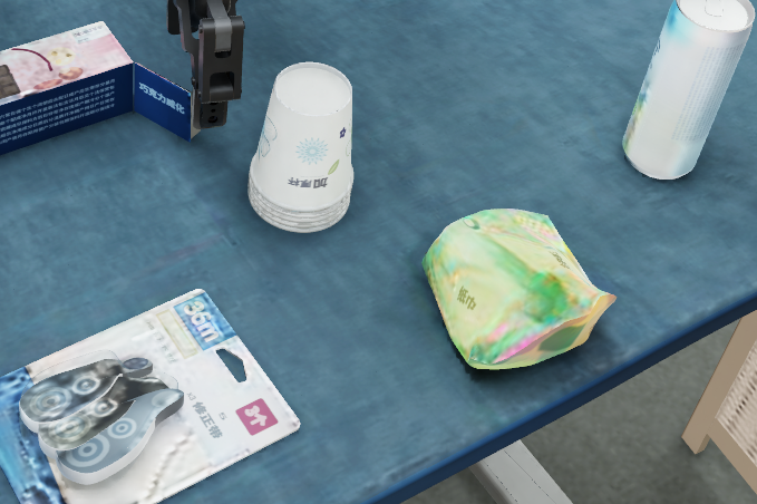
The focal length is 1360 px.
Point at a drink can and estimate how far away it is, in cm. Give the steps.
Position in the image: (660, 113)
Endpoints: (648, 65), (724, 95)
Span in the image = sqrt((724 - 648)^2 + (95 - 65)^2) = 82 px
Physical span: about 5.5 cm
Distance from the camera = focal length * physical span / span in the image = 1360 * 5.5 / 82 = 91.2 cm
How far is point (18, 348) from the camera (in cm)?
85.2
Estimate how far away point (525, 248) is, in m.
0.88
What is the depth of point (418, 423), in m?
0.83
